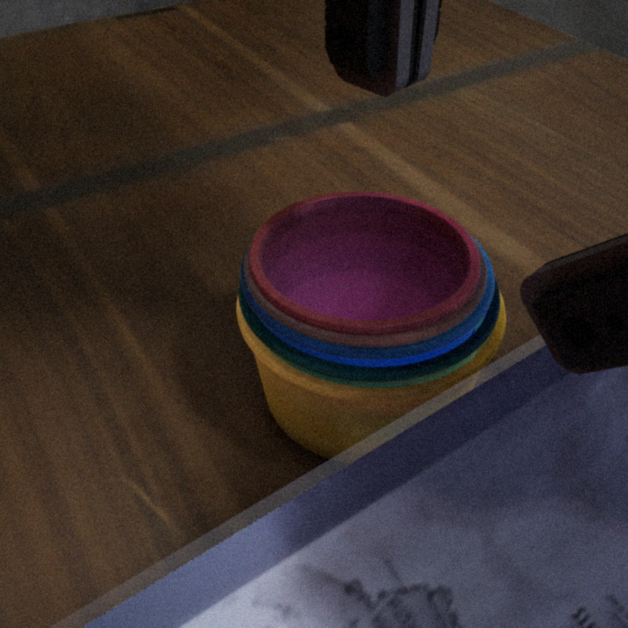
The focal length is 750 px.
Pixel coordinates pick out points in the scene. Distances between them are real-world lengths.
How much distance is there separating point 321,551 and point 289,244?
11.0cm

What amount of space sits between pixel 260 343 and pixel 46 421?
8.8 centimetres

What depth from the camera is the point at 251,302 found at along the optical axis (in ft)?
0.736

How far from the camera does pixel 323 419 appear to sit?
0.233 m

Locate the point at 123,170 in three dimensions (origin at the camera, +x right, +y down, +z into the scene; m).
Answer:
(-0.099, -0.075, 0.393)

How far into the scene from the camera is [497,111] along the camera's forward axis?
0.448 m

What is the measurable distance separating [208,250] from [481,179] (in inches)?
5.82

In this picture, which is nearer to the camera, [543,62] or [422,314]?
[422,314]

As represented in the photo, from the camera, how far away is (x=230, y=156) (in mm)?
405

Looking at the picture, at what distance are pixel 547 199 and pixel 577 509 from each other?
0.663 feet

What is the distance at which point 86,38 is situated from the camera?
1.748 ft

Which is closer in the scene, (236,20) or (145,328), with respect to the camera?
(145,328)

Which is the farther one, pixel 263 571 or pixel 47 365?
pixel 47 365

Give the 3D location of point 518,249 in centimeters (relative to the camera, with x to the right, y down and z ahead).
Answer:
(9.2, -2.9, 34.1)

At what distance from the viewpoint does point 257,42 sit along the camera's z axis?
0.528 m

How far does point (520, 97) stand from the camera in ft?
1.517

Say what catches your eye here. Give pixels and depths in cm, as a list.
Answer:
- cup [370, 260]: 27.2 cm

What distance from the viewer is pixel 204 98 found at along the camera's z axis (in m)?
0.459
